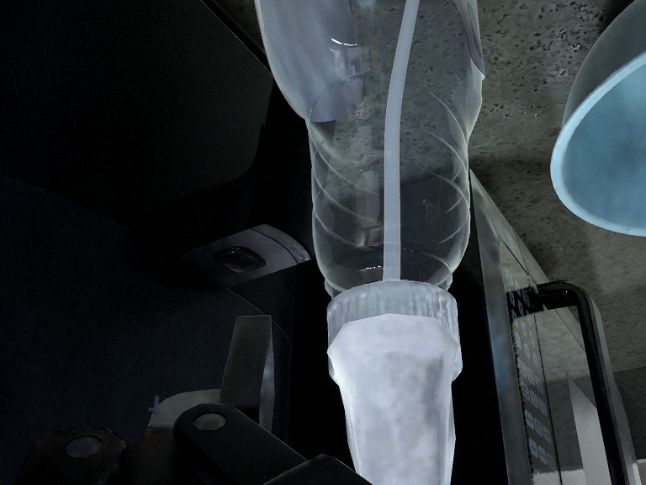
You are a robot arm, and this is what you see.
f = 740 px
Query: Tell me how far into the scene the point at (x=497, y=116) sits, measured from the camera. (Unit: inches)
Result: 18.2 in
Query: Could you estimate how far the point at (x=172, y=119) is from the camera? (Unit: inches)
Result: 12.4 in
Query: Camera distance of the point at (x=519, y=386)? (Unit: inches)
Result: 17.1 in
